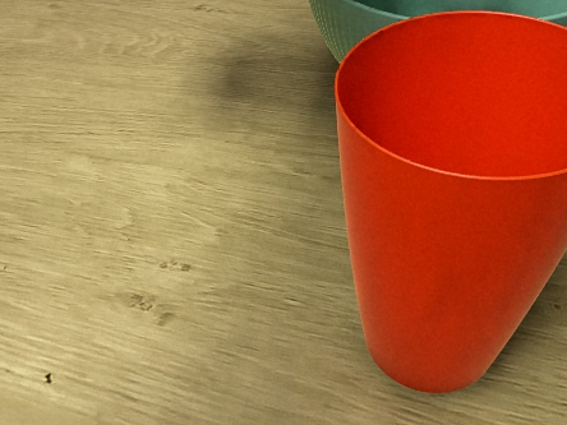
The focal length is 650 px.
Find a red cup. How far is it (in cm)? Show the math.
Position in the image: (474, 123)
Edges: (361, 323), (531, 16)
Apparent size = √((531 − 361)² + (323 − 16)²) = 351 px
True size ≈ 11.8 cm
Depth = focal length × true size ÷ apparent size = 650 × 11.8 ÷ 351 = 21.9 cm
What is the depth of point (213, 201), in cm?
35.0
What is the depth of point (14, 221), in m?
0.357
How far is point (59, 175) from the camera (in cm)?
37.9
